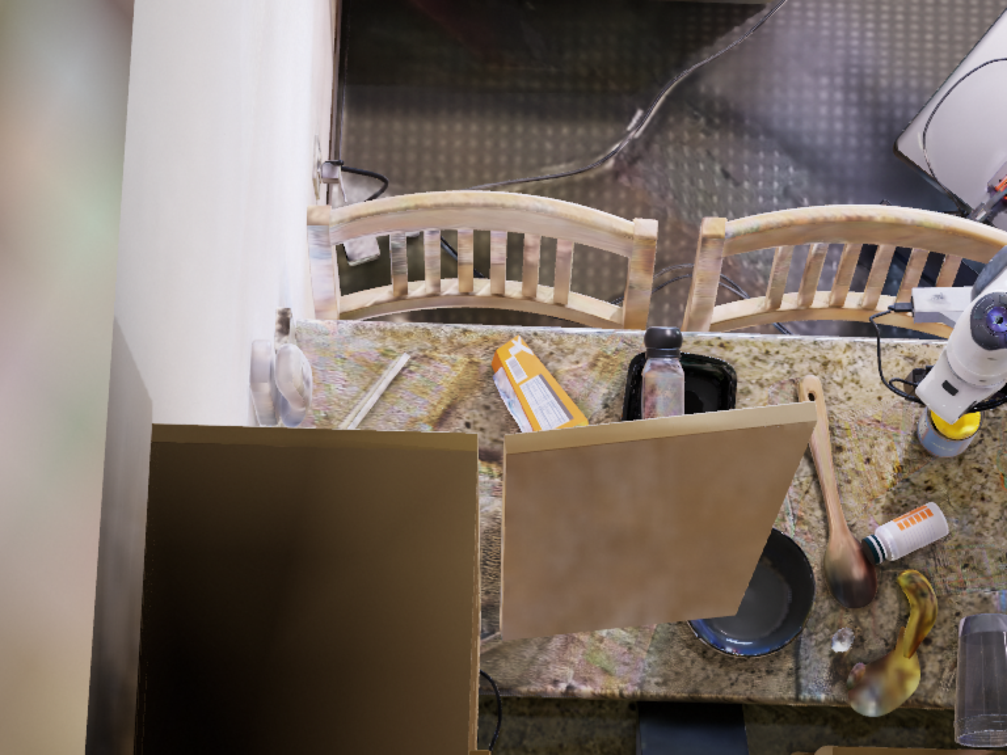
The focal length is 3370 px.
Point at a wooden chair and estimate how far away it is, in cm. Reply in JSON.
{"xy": [534, 209], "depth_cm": 451.9}
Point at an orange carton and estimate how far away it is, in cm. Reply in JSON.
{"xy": [525, 401], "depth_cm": 448.9}
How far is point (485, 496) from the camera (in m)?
4.507
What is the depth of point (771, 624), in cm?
446.1
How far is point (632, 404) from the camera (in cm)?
451.1
